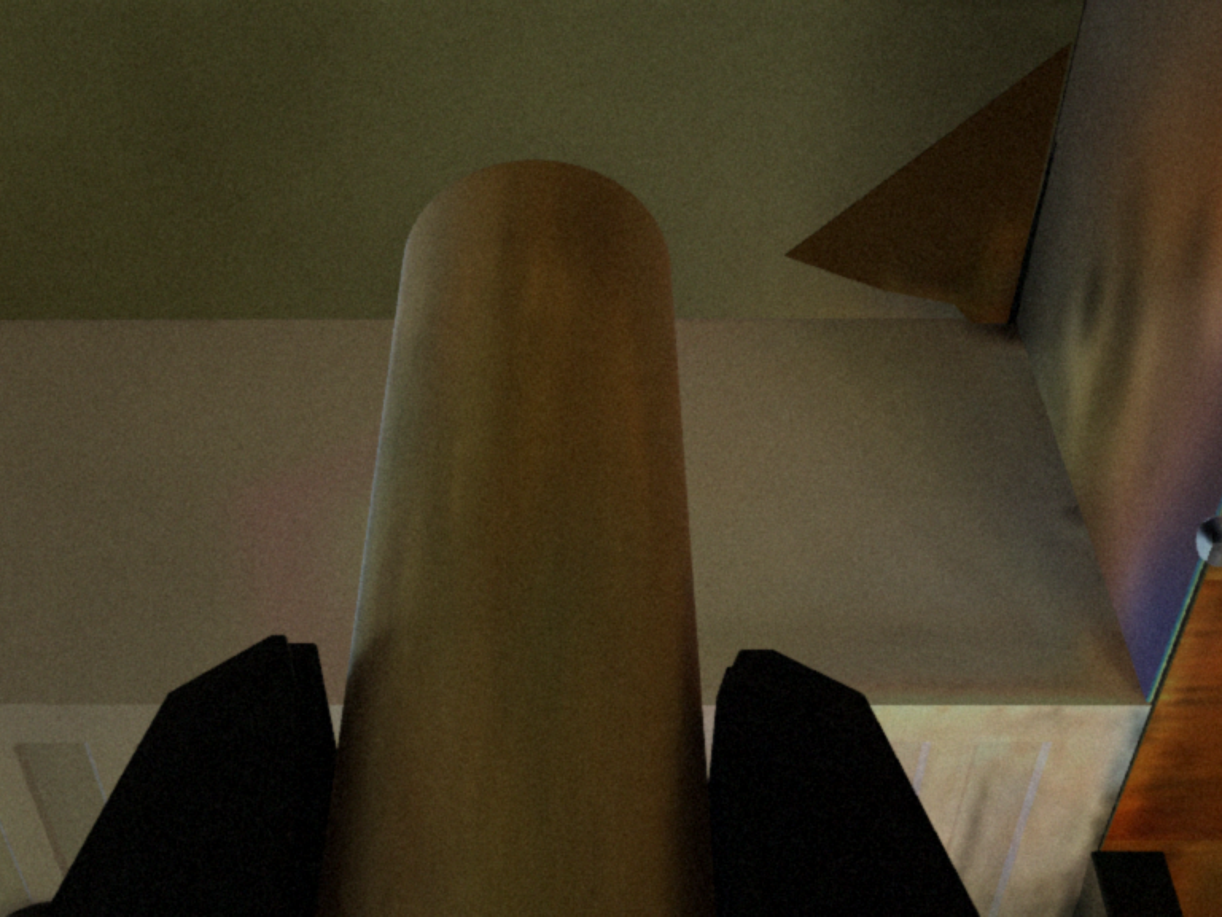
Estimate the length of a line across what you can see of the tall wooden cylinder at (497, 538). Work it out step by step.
Real size ≈ 2.7 cm
Opposite edges: (366, 538), (690, 538)
Size in the image = 690 - 366 = 324 px
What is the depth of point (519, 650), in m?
0.113
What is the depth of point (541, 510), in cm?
12.4
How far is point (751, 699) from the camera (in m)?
0.115
